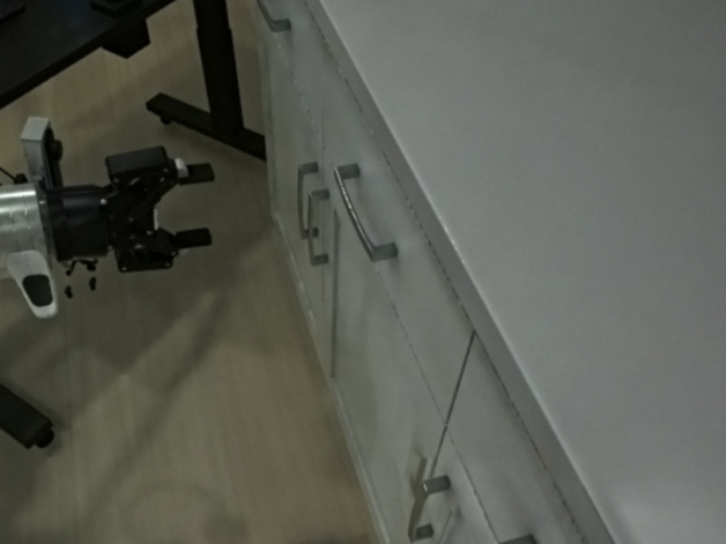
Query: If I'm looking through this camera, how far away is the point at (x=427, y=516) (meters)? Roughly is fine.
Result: 0.9 metres
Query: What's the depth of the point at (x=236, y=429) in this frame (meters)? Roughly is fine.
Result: 1.5 metres
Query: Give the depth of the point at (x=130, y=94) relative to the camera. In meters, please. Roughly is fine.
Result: 2.2 metres
